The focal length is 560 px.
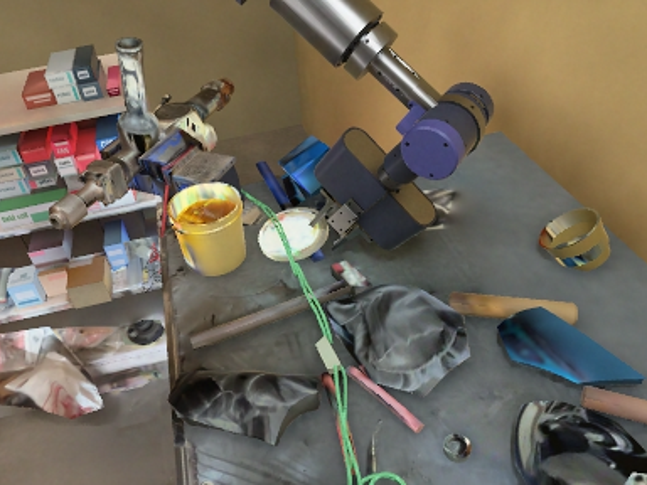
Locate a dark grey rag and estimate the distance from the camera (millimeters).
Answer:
[214,408], 641 millimeters

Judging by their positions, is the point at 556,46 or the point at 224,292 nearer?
the point at 224,292

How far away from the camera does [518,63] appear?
1071 millimetres

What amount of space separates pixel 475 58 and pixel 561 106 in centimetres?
29.8

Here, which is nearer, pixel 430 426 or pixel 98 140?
pixel 430 426

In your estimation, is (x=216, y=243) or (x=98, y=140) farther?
(x=98, y=140)

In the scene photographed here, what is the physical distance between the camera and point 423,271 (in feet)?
2.69

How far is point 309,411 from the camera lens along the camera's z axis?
646 millimetres

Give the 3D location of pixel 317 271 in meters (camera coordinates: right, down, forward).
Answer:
(-0.009, 0.043, 0.832)

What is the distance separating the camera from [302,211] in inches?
35.76

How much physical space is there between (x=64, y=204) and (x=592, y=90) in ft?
2.65

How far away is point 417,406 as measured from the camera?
25.69 inches

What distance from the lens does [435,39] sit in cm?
138.1

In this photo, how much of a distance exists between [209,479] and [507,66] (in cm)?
91.1

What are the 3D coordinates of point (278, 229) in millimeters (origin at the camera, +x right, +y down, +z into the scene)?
(-69, -19, 860)

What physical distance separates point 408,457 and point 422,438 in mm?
27

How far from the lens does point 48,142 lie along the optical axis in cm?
143.8

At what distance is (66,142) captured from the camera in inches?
55.14
